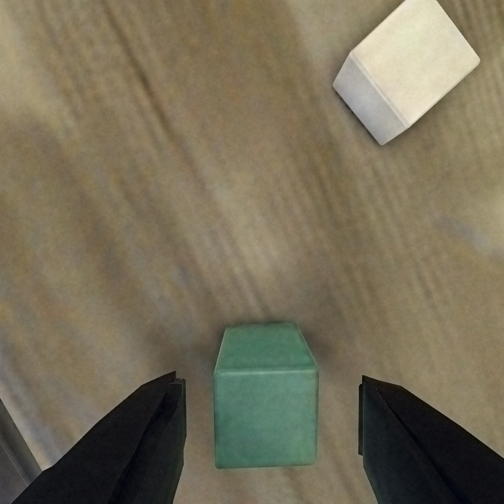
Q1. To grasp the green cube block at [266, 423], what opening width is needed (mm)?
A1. 29 millimetres

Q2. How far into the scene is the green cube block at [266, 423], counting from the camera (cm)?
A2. 6.0 centimetres

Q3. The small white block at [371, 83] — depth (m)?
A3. 0.068 metres

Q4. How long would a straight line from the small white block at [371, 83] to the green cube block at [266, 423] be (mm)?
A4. 106 millimetres

